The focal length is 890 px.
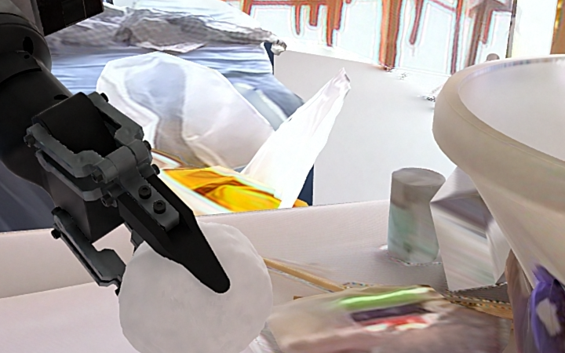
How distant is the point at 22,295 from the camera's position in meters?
0.66

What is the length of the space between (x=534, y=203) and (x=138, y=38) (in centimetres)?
129.5

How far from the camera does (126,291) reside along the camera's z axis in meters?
0.39

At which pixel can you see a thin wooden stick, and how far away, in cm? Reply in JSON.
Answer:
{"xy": [300, 276], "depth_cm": 71.7}

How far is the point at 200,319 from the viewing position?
372 mm

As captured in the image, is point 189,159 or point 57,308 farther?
point 189,159

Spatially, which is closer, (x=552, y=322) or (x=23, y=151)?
(x=23, y=151)

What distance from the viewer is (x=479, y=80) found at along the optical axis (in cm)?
59.7

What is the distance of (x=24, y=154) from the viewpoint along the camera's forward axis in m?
0.43

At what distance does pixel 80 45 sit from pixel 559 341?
4.049ft

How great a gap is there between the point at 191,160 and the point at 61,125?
778mm

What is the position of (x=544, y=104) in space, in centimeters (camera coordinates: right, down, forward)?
(19.4, -5.3, 64.7)

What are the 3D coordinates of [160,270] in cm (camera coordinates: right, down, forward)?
(-5.1, 3.9, 37.6)

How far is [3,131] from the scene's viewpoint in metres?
0.43

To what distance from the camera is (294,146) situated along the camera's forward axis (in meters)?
1.06

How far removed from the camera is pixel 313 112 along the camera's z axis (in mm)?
1073

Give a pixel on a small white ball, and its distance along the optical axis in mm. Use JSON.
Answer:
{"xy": [202, 327], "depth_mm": 372}

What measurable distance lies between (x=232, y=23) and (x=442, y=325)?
47.05 inches

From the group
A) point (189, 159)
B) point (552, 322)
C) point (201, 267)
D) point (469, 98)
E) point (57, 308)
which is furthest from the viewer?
point (189, 159)
